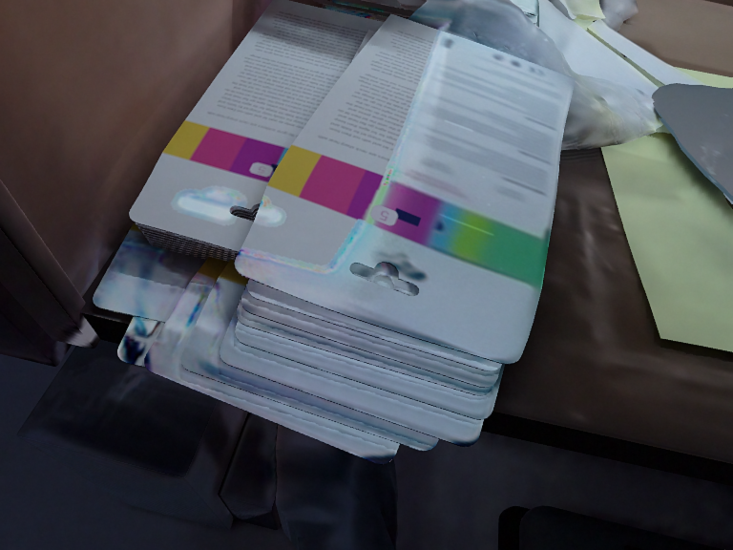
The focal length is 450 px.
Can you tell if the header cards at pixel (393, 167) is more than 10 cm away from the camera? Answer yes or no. yes
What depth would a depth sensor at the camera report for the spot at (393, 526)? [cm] about 55.5 cm
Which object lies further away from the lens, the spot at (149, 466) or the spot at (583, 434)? the spot at (149, 466)
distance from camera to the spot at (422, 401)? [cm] about 19.5 cm
